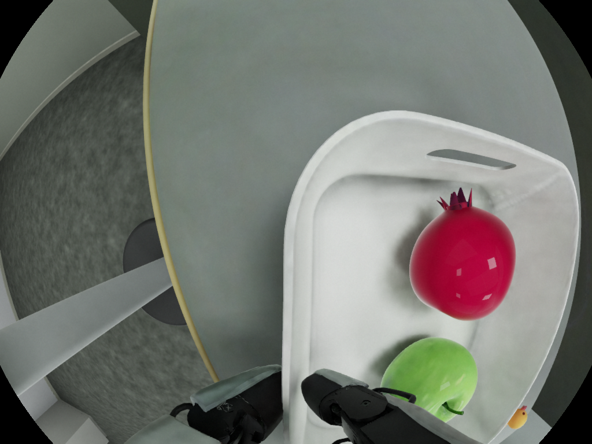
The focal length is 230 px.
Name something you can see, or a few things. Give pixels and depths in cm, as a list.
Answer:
- red pomegranate [454,276]: 9.6 cm

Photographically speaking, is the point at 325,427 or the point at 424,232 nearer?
the point at 424,232

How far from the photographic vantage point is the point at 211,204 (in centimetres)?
15.8

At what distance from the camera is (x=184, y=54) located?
0.15 m

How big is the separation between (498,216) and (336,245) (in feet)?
0.52

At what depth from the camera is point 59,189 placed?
92.0 centimetres

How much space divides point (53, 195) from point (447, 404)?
6.611 ft

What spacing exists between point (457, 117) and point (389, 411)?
0.22 m

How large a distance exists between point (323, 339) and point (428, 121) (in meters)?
0.17

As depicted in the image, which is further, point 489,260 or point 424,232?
point 424,232

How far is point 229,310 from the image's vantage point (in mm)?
164

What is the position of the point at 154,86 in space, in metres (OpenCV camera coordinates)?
(-0.126, -0.121, 0.150)

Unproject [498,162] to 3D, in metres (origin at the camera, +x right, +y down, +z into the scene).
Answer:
(0.200, -0.059, 0.156)

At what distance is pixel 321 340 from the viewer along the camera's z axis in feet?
0.54

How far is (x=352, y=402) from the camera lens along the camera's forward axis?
2.48 inches

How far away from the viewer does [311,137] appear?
0.15 m

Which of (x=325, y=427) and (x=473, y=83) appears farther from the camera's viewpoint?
(x=325, y=427)

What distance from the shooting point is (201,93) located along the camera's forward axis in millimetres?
151
